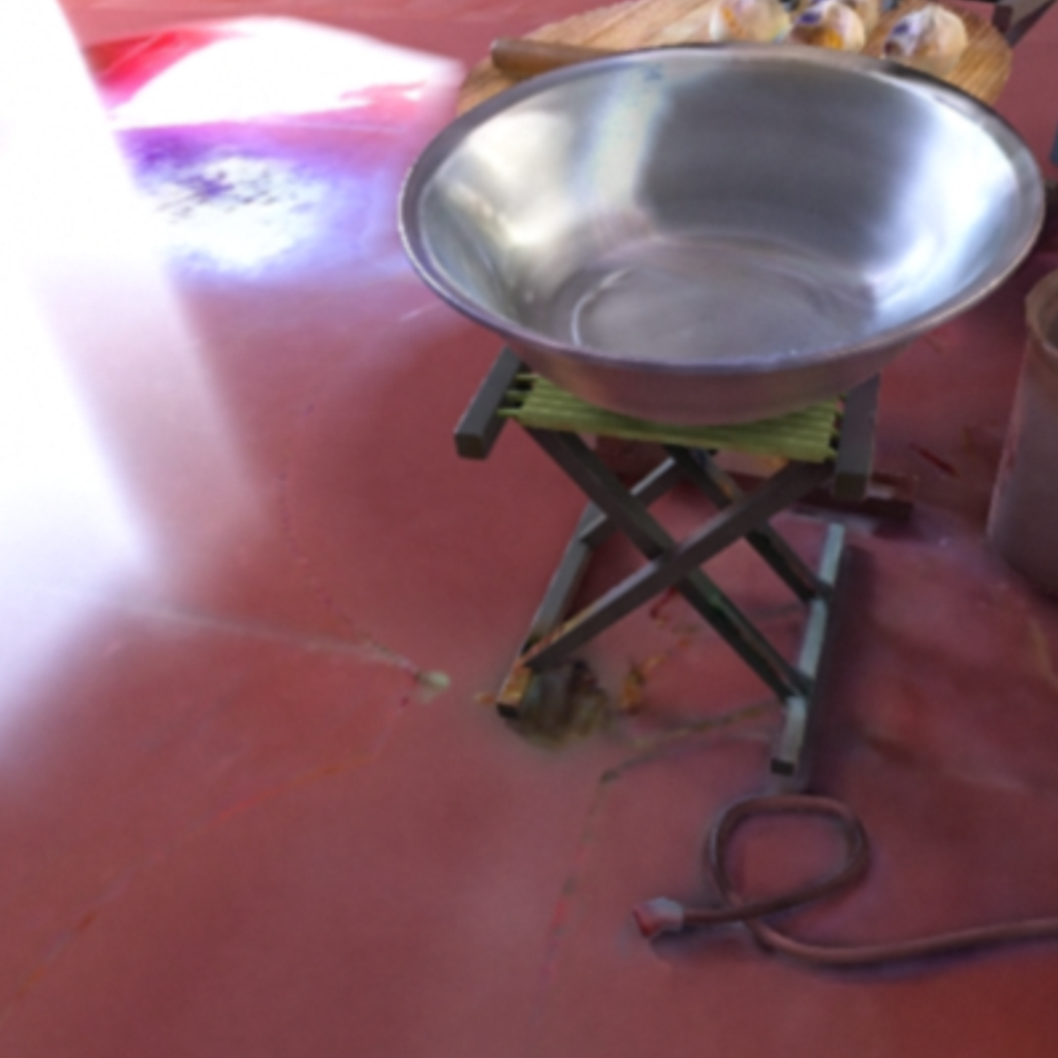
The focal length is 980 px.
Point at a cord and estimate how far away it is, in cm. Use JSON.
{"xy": [665, 910], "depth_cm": 67.5}
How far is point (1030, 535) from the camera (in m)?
0.857
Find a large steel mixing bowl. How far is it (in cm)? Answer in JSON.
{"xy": [543, 248], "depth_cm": 68.7}
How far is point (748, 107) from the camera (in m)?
0.690
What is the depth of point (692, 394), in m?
0.519
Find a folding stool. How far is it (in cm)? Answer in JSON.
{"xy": [548, 413], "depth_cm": 60.9}
